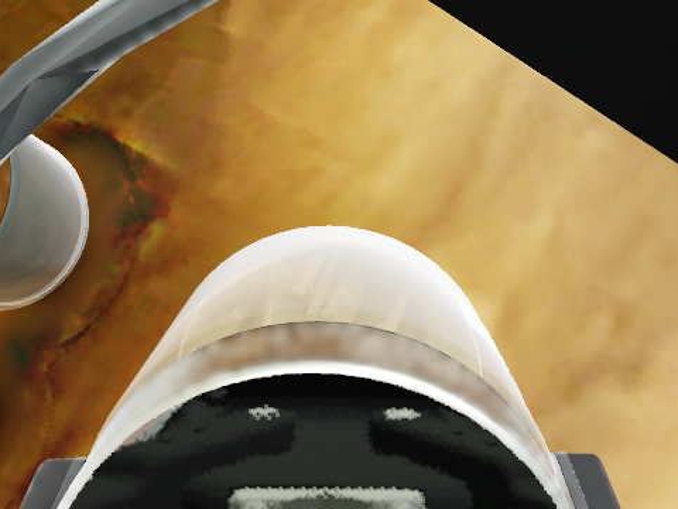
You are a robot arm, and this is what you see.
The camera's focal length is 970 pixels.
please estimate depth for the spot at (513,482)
Looks like 11.6 centimeters.
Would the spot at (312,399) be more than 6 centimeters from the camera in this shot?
yes
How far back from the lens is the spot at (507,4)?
About 110.5 centimeters from the camera.
